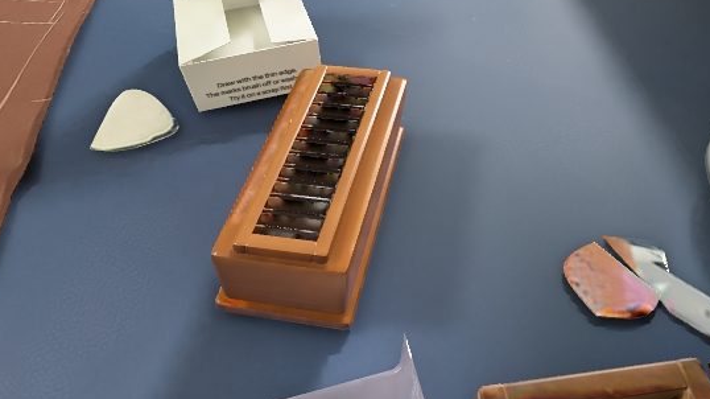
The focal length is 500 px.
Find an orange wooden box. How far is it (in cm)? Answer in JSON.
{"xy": [287, 200], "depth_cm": 23.7}
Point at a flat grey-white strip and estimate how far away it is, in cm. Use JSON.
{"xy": [705, 315], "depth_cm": 28.0}
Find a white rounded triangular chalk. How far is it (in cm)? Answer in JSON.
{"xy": [118, 131], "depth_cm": 34.2}
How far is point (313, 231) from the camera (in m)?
0.225
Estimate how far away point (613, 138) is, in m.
0.371
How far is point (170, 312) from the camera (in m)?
0.269
